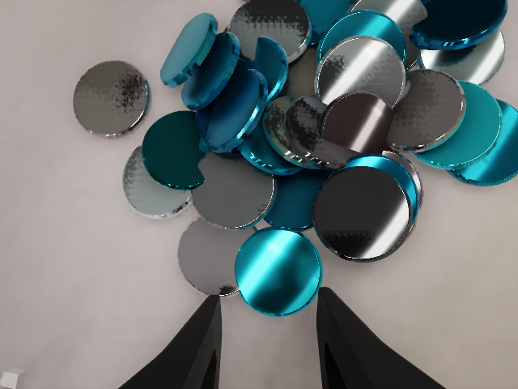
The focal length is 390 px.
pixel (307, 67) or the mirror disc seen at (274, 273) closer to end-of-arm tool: the mirror disc seen at (274, 273)
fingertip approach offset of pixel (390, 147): 28 mm
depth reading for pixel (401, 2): 119 mm
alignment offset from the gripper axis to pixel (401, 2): 40 mm to the right, 79 mm up
